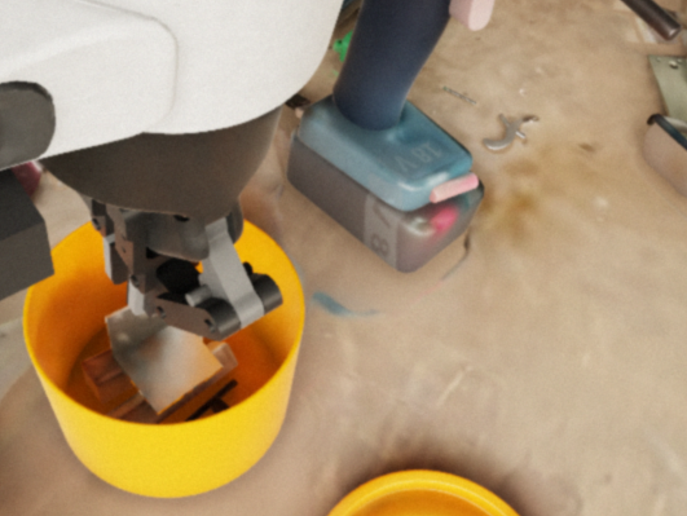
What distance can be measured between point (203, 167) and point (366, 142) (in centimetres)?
23.8

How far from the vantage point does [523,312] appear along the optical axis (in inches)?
17.82

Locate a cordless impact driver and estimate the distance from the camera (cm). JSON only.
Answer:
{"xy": [404, 168], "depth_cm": 41.5}

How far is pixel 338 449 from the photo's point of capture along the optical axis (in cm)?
38.6

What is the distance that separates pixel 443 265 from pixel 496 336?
0.182ft

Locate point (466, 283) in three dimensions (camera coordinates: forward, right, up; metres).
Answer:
(0.458, 0.075, -0.016)

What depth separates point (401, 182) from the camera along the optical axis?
0.410 m

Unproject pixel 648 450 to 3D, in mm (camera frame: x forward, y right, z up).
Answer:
(413, 169, -107)

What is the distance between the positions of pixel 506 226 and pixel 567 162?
0.274ft

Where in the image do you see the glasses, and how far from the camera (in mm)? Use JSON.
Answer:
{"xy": [665, 136], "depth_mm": 519}

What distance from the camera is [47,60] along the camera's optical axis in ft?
0.428

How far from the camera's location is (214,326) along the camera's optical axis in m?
0.237

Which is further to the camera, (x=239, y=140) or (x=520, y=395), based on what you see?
(x=520, y=395)

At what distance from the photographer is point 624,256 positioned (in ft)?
1.609

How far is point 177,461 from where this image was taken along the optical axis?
31.7 cm

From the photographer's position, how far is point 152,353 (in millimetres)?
370

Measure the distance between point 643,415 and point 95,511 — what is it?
11.68 inches

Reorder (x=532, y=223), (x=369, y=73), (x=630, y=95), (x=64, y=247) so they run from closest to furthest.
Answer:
(x=64, y=247), (x=369, y=73), (x=532, y=223), (x=630, y=95)

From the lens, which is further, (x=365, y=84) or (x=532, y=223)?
(x=532, y=223)
